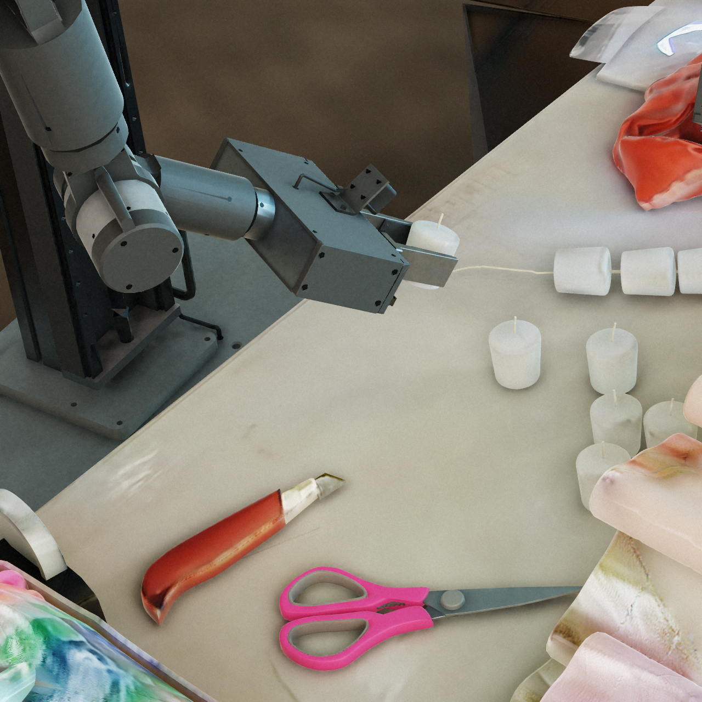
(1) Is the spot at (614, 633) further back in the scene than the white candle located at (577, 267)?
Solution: No.
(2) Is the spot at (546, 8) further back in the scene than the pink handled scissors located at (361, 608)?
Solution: Yes.
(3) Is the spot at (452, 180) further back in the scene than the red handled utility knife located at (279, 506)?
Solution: Yes.
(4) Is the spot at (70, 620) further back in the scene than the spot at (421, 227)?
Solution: No.
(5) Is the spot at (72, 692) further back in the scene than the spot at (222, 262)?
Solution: No.
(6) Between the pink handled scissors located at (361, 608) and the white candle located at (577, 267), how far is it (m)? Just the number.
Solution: 0.37
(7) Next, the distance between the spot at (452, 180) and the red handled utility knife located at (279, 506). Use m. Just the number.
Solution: 1.61
